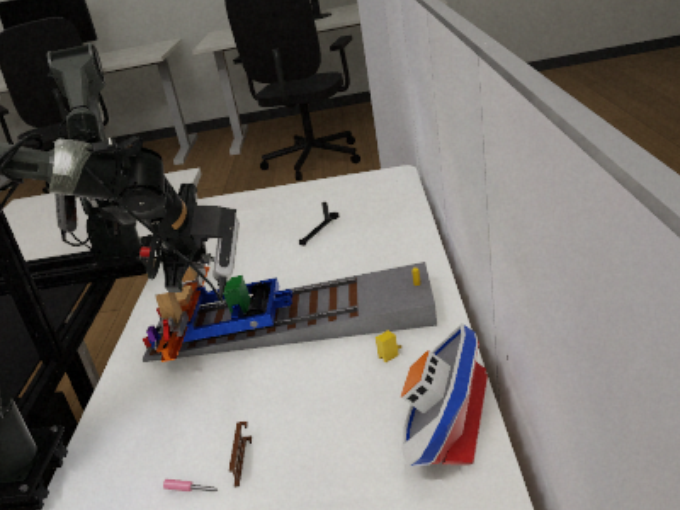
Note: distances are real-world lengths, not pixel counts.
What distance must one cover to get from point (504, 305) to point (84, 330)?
0.795 metres

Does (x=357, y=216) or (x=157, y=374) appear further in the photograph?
(x=357, y=216)

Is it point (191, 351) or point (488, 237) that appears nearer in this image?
point (488, 237)

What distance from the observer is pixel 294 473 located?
31.64 inches

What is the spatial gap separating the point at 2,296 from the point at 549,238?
1.184 m

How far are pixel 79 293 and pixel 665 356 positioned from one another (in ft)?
3.834

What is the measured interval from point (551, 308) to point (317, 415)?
0.395 metres

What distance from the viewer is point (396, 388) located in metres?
0.915

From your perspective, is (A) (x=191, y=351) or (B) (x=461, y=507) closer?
(B) (x=461, y=507)

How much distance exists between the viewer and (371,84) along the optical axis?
232.1 centimetres

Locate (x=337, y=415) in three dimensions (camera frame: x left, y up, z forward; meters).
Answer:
(0.004, -0.217, 0.884)

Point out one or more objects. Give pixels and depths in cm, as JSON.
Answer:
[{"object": "grey slab", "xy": [368, 308], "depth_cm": 104.2}, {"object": "green block", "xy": [238, 294], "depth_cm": 105.8}, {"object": "ladder", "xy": [238, 464], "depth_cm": 81.4}, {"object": "boat", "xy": [437, 425], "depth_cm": 73.5}]

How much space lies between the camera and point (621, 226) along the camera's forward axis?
418mm

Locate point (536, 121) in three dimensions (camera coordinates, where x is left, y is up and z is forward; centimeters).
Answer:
(-16.8, 11.4, 57.0)

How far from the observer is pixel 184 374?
3.347 ft

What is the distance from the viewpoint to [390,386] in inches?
36.24

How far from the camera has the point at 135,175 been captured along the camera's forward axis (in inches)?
29.56

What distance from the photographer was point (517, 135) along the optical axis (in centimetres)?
64.1
